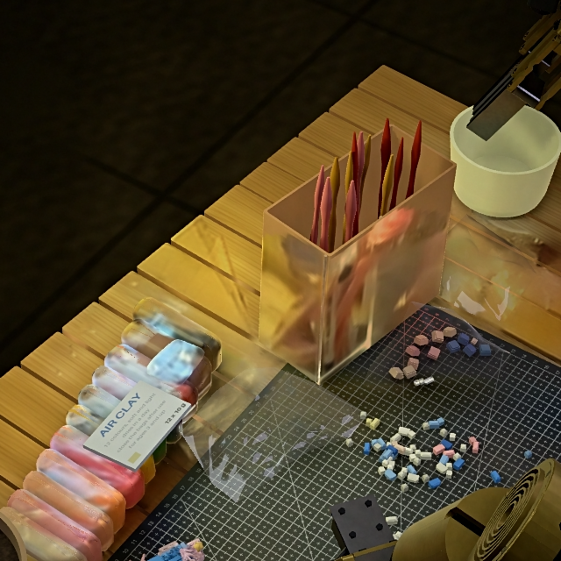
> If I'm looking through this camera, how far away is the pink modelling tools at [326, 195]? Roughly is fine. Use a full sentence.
The pink modelling tools at [326, 195] appears at a camera distance of 1.3 m.
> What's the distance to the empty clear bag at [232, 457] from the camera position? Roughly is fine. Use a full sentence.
The empty clear bag at [232, 457] has a depth from the camera of 1.3 m.
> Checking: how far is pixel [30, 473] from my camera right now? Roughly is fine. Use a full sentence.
Along the camera's viewing axis, pixel [30, 473] is 1.3 m out.
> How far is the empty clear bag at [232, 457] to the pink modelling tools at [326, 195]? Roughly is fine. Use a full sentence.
The empty clear bag at [232, 457] and the pink modelling tools at [326, 195] are 0.2 m apart.
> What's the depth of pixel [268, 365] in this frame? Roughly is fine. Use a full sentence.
The camera's distance to pixel [268, 365] comes out to 1.4 m.
